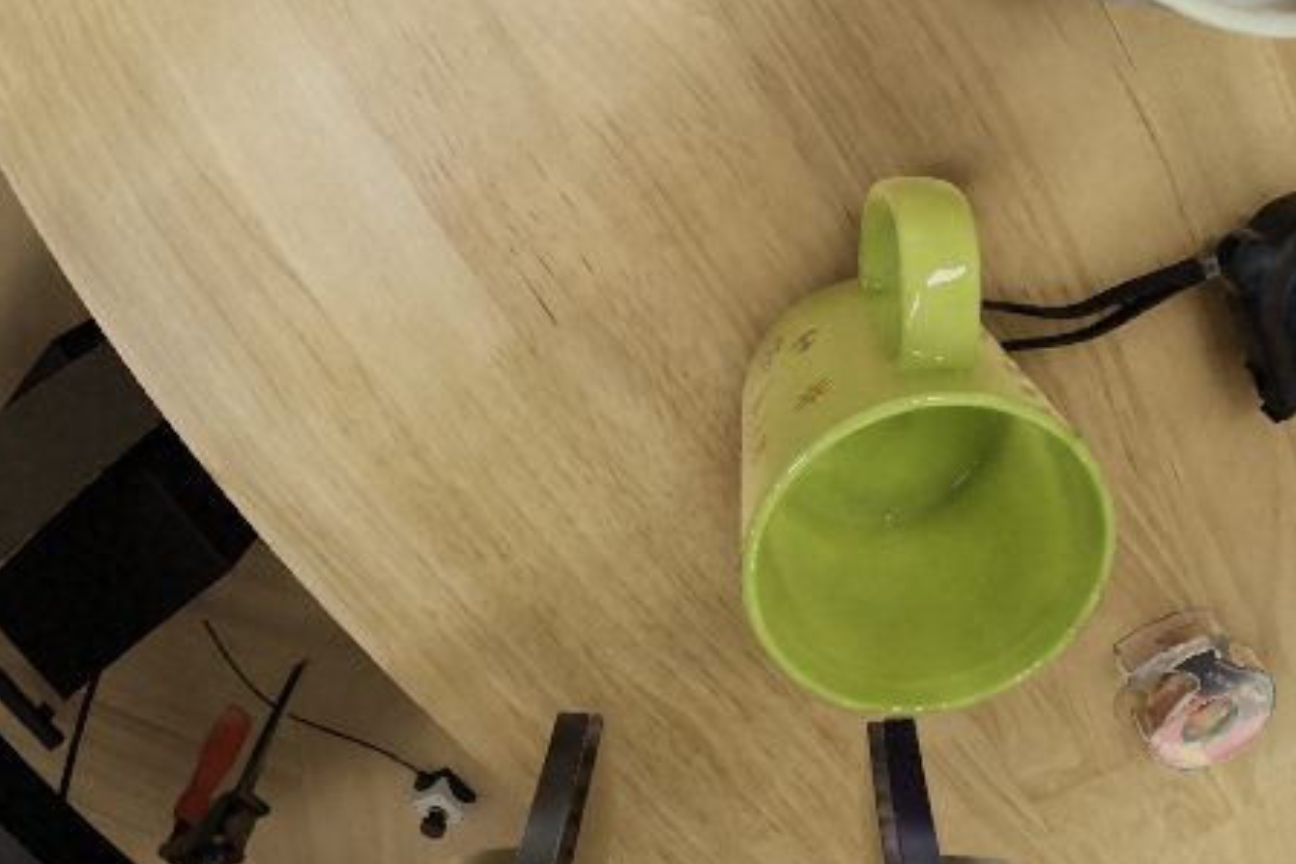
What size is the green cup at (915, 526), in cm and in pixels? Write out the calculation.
True size: about 11.8 cm
Edges: (801, 301), (999, 692)
Apparent size = sqrt((999 - 801)^2 + (692 - 301)^2) = 438 px
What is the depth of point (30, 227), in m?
0.860
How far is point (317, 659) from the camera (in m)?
1.149
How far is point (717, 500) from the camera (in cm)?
28.1
